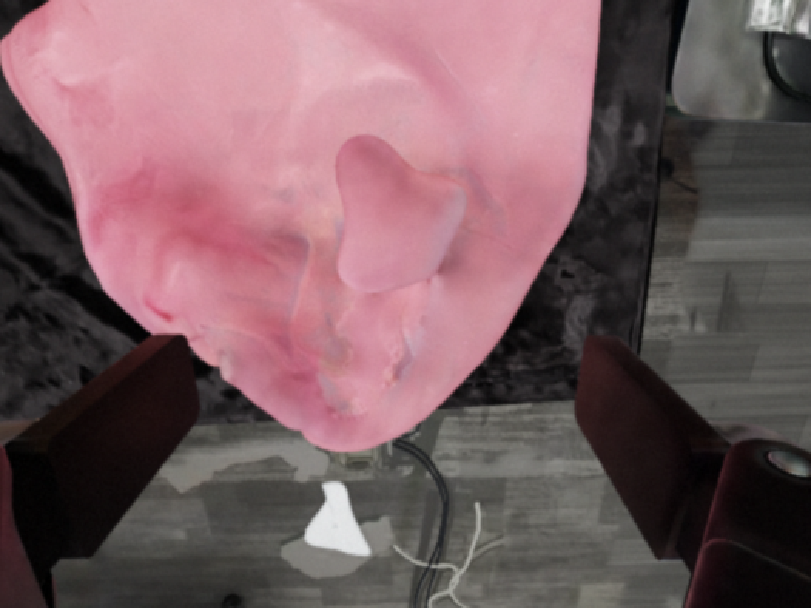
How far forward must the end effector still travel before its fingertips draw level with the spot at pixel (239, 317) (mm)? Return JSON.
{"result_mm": 69}
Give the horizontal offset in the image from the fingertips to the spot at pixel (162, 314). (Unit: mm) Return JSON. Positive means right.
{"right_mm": -108}
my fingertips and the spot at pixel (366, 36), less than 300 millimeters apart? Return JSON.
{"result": true}
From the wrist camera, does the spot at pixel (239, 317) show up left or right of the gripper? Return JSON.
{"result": "left"}
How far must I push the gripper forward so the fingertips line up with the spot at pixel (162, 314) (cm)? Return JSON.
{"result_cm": 8.1}
